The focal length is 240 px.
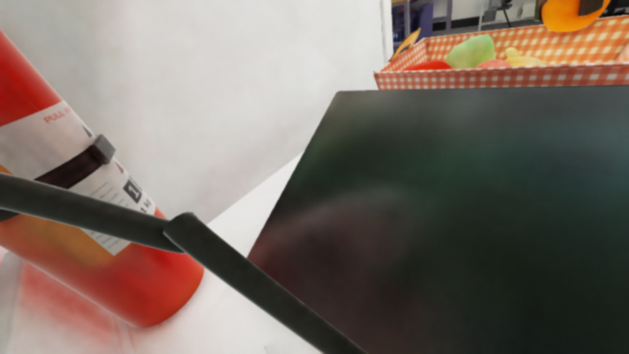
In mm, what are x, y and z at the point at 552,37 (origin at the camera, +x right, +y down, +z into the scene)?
(330, -193, 333)

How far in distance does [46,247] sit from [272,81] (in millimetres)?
352

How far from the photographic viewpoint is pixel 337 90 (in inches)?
21.50

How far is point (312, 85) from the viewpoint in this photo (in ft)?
1.603

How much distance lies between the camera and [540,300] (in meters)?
0.131

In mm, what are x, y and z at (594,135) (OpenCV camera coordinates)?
(183, -27, 157)

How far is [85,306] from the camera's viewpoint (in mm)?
215

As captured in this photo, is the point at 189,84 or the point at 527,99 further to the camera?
the point at 189,84

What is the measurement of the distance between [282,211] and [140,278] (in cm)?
12.9

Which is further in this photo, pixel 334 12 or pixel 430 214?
pixel 334 12

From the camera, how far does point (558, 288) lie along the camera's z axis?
130 millimetres

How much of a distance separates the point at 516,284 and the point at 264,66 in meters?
0.411

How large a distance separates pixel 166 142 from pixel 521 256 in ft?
1.260

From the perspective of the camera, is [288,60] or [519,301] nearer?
[519,301]

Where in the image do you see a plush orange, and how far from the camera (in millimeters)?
(554, 10), 277 millimeters

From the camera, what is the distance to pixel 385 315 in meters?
0.159

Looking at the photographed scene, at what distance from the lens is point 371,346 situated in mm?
154

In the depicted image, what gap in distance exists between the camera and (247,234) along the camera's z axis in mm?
294
